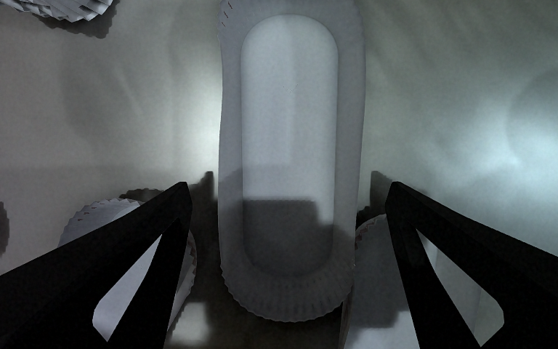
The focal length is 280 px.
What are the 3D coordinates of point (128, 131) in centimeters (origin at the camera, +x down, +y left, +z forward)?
(-2.2, 7.7, 14.5)

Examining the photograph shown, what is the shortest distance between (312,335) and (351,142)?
11.2cm

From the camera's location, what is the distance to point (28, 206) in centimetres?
15.0

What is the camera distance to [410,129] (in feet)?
0.478

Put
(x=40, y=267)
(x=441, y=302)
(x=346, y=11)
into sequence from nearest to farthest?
(x=40, y=267)
(x=441, y=302)
(x=346, y=11)

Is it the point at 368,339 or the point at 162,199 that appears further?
the point at 368,339

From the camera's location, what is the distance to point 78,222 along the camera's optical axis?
128 mm

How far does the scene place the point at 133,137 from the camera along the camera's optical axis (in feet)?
0.478

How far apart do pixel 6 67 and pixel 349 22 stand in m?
0.167

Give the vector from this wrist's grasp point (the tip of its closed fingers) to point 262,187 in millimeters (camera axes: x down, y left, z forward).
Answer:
(-1, 13, 32)

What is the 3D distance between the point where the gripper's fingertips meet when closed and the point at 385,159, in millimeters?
62

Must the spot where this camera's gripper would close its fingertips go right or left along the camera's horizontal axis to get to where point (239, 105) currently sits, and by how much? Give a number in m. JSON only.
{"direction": "left", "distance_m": 0.024}

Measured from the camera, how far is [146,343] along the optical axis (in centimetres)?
8.6

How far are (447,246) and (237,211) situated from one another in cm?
9.4

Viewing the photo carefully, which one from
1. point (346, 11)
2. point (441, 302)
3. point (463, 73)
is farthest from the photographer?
point (463, 73)

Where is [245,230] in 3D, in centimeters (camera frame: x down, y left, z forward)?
(3.0, 1.8, 15.2)

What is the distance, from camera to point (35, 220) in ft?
0.497

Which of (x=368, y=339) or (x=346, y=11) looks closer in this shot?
(x=346, y=11)

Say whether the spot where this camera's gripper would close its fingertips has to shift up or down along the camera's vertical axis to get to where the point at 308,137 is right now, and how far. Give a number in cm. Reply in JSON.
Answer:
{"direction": "up", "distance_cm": 2.7}

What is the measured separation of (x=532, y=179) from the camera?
0.490ft

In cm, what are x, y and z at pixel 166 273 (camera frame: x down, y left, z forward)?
(3.4, 3.9, 9.7)

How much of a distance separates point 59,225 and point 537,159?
0.837ft

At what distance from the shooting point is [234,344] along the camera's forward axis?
16.2cm

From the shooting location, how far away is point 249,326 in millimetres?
161

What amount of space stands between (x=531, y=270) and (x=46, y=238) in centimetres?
20.1

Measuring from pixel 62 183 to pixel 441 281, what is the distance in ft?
0.677

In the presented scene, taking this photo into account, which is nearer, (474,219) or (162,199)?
(162,199)
